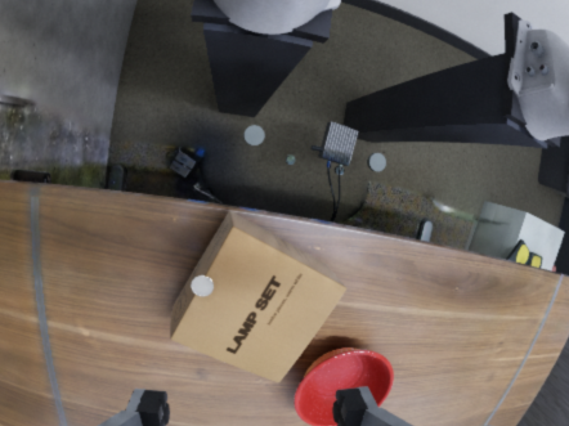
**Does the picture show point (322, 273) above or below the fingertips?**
Above.

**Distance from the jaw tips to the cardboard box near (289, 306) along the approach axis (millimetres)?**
208 millimetres.

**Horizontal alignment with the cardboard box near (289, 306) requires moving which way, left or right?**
Right.

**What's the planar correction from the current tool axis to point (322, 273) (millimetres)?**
Right: 85 millimetres and down: 15 millimetres.

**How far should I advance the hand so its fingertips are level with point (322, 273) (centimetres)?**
21.4 centimetres.

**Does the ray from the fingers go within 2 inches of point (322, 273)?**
No.

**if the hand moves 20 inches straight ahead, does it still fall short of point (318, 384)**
No.

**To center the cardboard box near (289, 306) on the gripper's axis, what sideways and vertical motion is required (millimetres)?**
Right: 49 millimetres and down: 52 millimetres.

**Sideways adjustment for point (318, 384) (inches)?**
Right: 5.0 inches.

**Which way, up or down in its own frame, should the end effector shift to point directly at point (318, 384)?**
Down.

